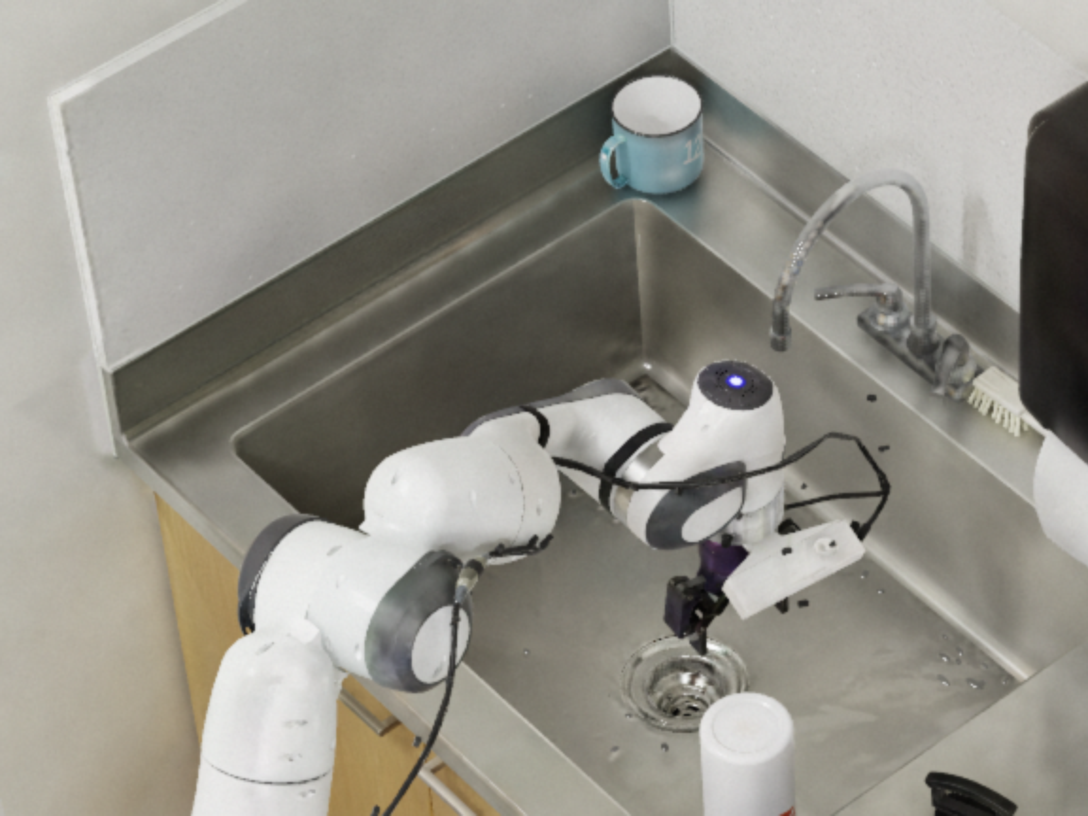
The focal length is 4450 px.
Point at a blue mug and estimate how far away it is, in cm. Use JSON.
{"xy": [663, 121], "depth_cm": 484.1}
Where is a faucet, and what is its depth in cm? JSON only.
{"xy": [905, 331], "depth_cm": 461.2}
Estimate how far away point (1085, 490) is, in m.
4.197
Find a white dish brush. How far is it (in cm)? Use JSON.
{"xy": [998, 388], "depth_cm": 453.0}
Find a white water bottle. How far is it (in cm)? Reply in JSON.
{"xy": [733, 731], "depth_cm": 428.7}
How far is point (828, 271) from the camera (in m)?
4.705
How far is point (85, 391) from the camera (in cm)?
451.1
